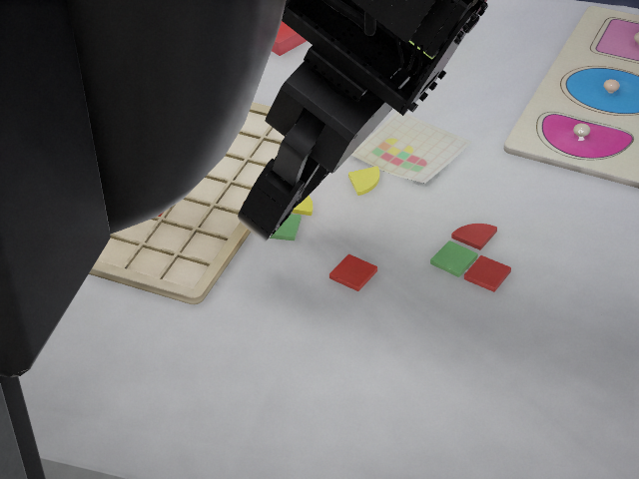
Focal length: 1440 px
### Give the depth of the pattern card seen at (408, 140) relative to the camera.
113.4 centimetres

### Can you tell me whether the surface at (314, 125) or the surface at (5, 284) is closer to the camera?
the surface at (5, 284)

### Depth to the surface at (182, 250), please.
104.3 centimetres

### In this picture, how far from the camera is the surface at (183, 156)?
60.7 centimetres

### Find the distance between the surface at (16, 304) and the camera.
52.7 centimetres

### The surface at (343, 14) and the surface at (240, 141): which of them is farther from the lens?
the surface at (240, 141)

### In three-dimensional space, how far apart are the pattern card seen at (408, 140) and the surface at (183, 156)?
54.4 centimetres

